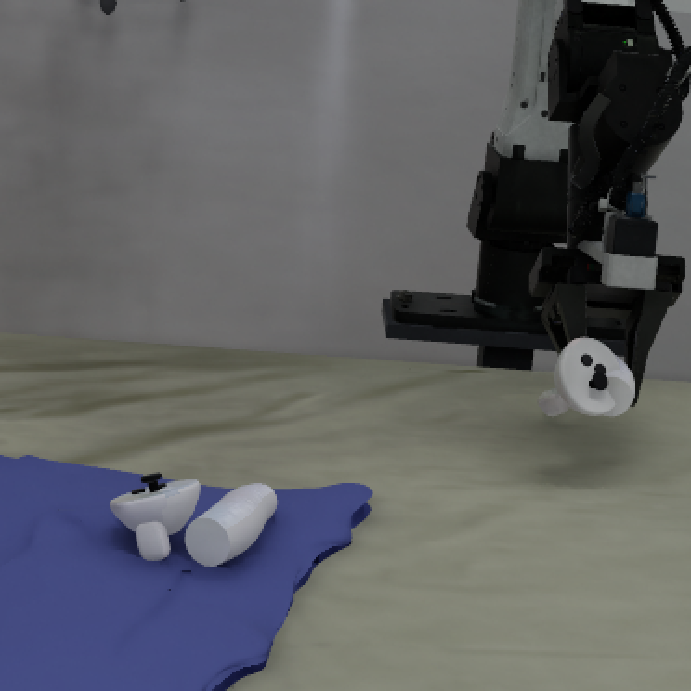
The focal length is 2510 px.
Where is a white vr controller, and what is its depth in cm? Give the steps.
Position in the image: (602, 381)
Edge pixels: (586, 338), (586, 413)
Span in pixels = 413 - 338 = 75 px
Physical span ≈ 5.3 cm
Distance = focal length × physical span / span in pixels = 2510 × 5.3 / 75 = 177.4 cm
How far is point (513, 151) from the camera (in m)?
2.024
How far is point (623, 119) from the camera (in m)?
1.699
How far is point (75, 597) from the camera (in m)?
1.417
